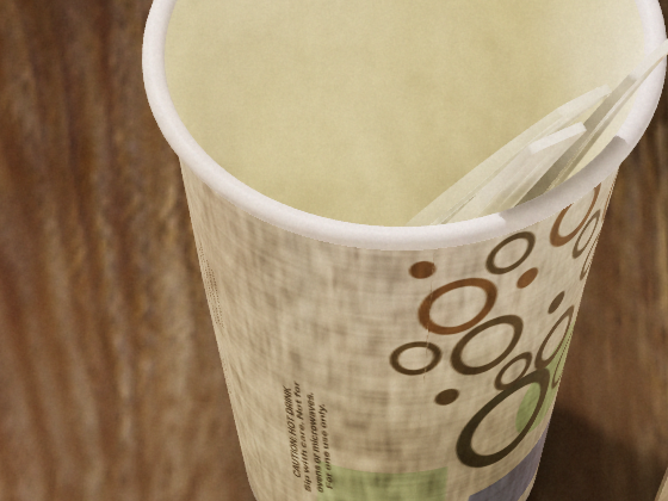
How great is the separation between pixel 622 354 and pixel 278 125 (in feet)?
0.301

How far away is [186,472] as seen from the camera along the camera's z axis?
0.707m

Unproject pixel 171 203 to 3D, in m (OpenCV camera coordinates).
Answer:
(-0.033, -0.010, 0.753)

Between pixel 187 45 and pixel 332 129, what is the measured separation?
5.4cm

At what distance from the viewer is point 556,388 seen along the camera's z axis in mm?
676

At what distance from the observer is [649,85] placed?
0.615 meters

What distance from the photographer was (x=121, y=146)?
30.04 inches

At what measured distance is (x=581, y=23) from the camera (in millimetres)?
651

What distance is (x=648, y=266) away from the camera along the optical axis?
2.432ft

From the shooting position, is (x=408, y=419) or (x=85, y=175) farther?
(x=85, y=175)

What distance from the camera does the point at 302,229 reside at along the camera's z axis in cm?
59.7

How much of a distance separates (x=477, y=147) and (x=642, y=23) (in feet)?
0.229

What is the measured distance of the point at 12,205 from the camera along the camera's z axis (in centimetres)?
75.2

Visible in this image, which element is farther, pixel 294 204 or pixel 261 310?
pixel 294 204

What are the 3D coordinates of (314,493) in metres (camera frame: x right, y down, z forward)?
(-0.004, 0.044, 0.674)

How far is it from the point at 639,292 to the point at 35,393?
0.122 m

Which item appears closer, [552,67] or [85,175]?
[552,67]
